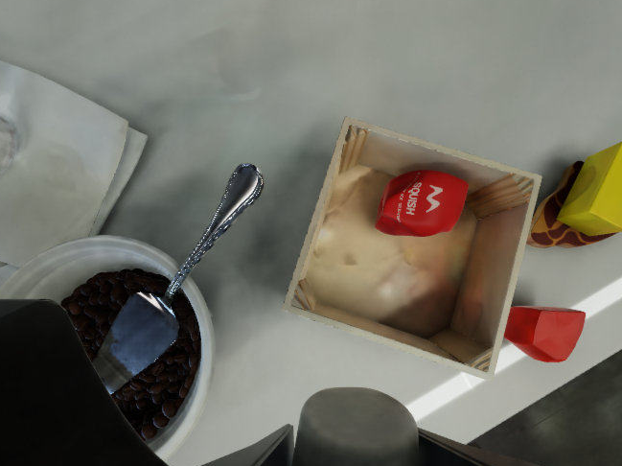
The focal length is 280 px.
Please compute the straight-line distance between the red faceted block at column 555, row 325 and the metal utensil at column 126, row 357. Report lengths in meters. Reply in plain English.
Answer: About 0.302 m, straight-line.
Please compute the straight-line distance between pixel column 355, row 421 and pixel column 370, row 107. Report lengths in meters. Reply in plain English.
Answer: About 0.241 m, straight-line.
Please compute the straight-line distance between pixel column 497, row 207 and pixel column 340, row 423. Report lengths in meters. Reply in plain English.
Answer: About 0.187 m, straight-line.
Please compute the straight-line distance between pixel column 198, row 266 and pixel column 223, row 387. Report lengths in meters. Reply in plain English.
Answer: About 0.101 m, straight-line.
Tell me which of the red faceted block at column 555, row 325 and pixel column 223, row 387 is more distant from the lens. Reply in plain English.
Answer: I think pixel column 223, row 387.
